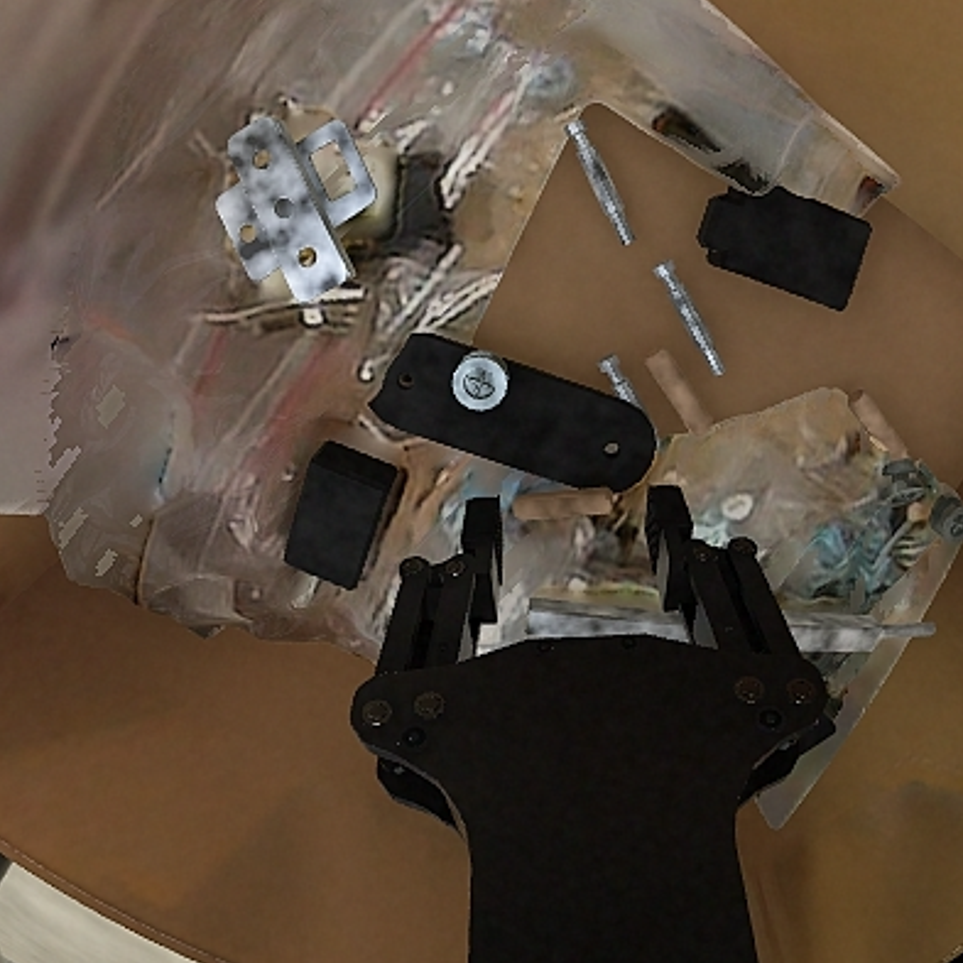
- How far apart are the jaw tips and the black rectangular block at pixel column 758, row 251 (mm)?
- 88 millimetres
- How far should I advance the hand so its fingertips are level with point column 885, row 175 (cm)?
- 3.1 centimetres
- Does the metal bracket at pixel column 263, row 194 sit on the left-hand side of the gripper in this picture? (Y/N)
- Y
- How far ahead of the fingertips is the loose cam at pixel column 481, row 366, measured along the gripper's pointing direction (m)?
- 0.019 metres
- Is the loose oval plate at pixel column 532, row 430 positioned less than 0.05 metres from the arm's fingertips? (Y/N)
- Y
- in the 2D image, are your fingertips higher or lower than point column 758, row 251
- lower
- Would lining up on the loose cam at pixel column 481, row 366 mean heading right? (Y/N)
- N
